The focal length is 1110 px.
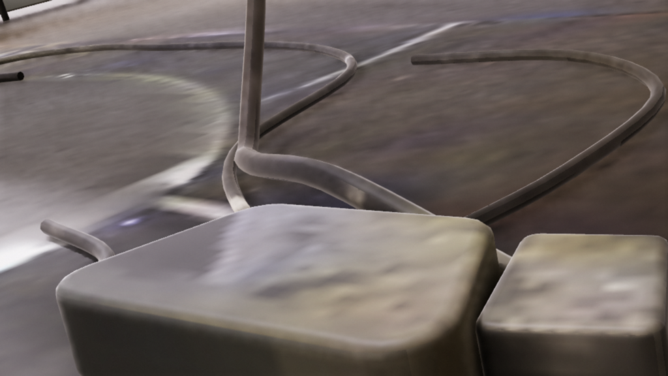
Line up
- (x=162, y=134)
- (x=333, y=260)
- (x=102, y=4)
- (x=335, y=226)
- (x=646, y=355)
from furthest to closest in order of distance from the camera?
(x=102, y=4), (x=162, y=134), (x=335, y=226), (x=333, y=260), (x=646, y=355)

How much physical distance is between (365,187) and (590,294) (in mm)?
102

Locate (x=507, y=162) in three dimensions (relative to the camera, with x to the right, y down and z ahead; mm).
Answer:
(59, -9, 376)

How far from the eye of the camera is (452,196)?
352mm

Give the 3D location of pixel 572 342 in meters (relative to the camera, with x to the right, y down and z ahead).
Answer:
(0.043, 0.028, 0.200)

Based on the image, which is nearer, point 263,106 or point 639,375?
point 639,375

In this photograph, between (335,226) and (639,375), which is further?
(335,226)

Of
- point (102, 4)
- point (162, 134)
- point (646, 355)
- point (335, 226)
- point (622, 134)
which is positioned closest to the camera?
point (646, 355)

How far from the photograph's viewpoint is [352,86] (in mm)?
560

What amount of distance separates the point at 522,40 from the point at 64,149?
0.800ft

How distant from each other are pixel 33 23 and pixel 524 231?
1154mm

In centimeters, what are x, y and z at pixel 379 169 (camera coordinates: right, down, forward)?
(1.6, -0.7, 40.1)

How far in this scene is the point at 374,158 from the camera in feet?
1.368

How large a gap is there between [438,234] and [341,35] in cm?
50.5

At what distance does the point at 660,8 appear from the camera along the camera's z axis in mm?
594

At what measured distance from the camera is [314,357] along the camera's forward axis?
20.5 cm

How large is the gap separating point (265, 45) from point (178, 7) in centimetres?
45.9

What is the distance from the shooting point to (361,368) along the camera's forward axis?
0.197 meters

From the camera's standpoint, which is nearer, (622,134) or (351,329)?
(351,329)

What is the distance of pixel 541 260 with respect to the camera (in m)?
0.233

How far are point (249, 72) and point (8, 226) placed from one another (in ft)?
0.387

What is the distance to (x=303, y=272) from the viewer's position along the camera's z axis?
0.779 feet

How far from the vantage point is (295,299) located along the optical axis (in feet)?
0.732
